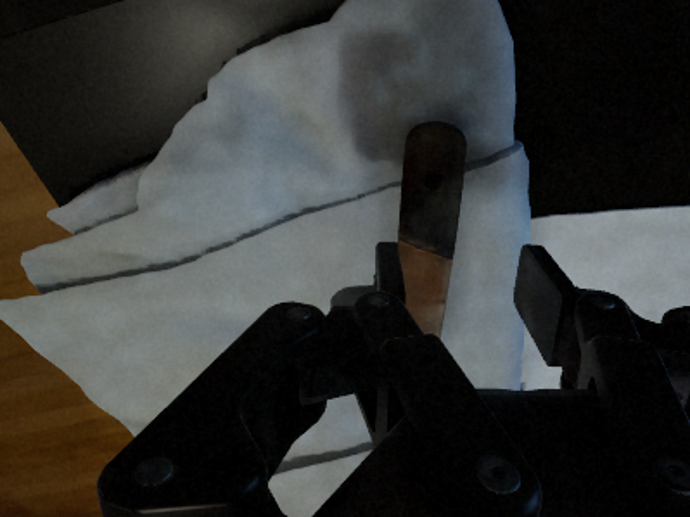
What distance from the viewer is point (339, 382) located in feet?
0.403

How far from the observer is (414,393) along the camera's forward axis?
88mm

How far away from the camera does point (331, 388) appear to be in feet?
0.403

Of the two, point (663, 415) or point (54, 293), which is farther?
point (54, 293)

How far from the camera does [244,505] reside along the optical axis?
0.076m

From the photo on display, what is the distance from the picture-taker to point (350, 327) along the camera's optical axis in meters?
0.124

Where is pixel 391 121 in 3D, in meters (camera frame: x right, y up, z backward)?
(0.017, 0.051, -0.194)

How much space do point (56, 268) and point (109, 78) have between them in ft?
0.285

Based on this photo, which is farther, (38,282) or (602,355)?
(38,282)

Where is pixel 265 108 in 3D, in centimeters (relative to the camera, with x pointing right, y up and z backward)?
(-2.8, 5.4, -19.3)

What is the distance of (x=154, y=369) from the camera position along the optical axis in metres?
0.262

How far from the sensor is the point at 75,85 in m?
0.203

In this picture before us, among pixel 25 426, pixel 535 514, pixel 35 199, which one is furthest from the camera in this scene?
pixel 25 426

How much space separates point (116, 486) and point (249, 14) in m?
0.161

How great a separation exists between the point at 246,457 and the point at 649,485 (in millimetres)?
57

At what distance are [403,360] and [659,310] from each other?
0.707 ft

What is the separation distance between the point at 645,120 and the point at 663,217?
1.84 inches

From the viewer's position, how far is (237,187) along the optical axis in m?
0.208

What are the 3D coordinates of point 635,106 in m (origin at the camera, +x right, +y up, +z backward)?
(0.115, 0.060, -0.201)

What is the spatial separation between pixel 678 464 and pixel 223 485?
0.064m

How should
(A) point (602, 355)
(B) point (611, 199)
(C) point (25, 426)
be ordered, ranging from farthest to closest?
(C) point (25, 426), (B) point (611, 199), (A) point (602, 355)

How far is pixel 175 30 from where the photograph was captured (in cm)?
19.1

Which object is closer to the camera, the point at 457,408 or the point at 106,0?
the point at 457,408
